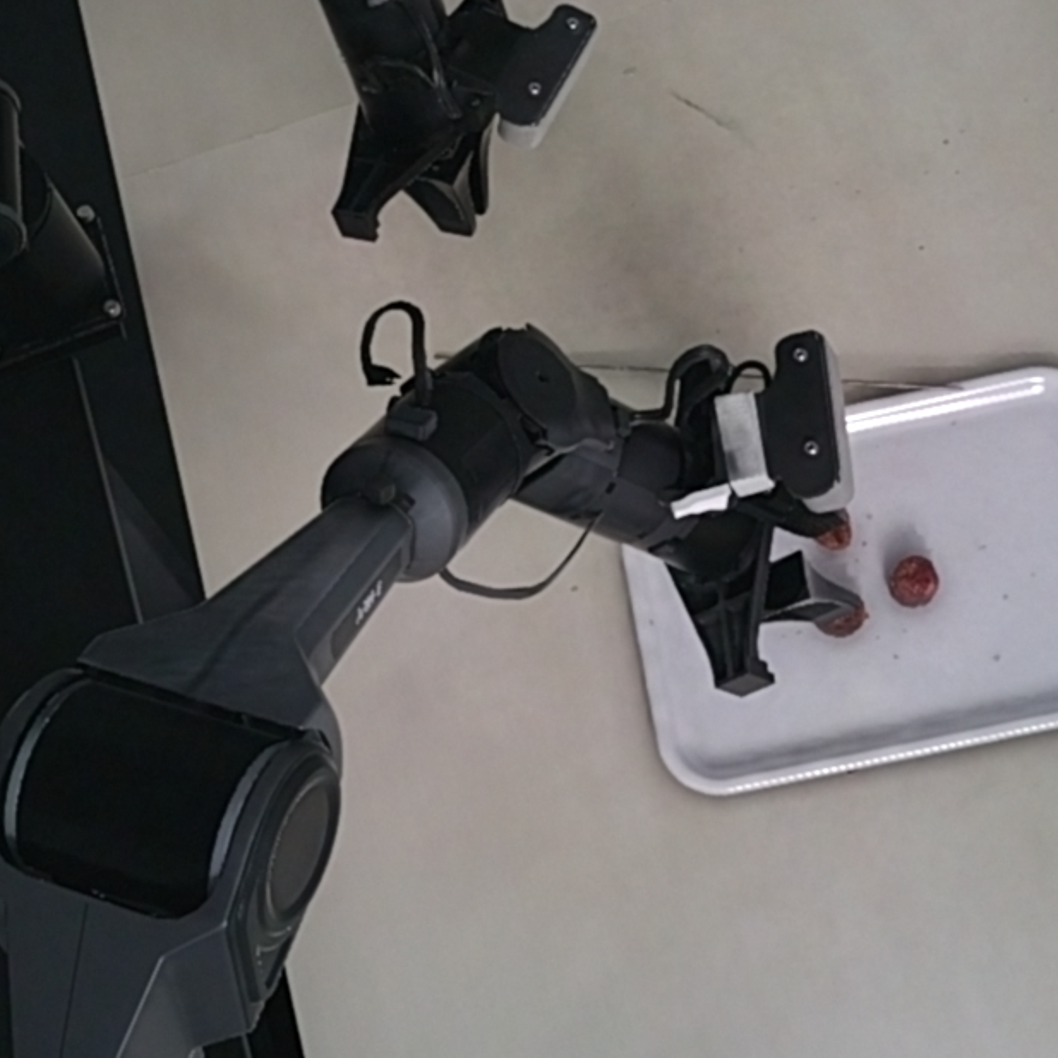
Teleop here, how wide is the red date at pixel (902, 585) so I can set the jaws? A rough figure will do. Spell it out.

three centimetres

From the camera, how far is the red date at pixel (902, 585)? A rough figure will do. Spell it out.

one hundred two centimetres

